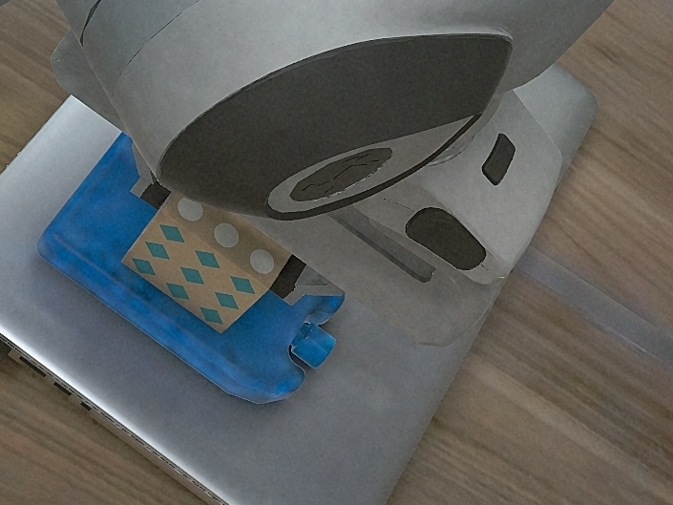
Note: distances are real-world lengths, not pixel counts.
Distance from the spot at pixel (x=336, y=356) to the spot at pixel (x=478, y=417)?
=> It's about 98 mm.
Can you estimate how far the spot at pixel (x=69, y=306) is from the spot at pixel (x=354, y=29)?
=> Roughly 319 mm.
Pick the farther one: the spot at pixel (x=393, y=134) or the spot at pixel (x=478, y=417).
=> It's the spot at pixel (x=478, y=417).
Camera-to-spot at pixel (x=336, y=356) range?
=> About 725 mm from the camera.
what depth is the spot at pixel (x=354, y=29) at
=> About 390 mm.
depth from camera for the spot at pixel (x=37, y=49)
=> Depth: 748 mm.
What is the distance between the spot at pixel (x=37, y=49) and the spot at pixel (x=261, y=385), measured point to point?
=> My estimate is 212 mm.
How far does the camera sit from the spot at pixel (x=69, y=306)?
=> Maybe 671 mm.
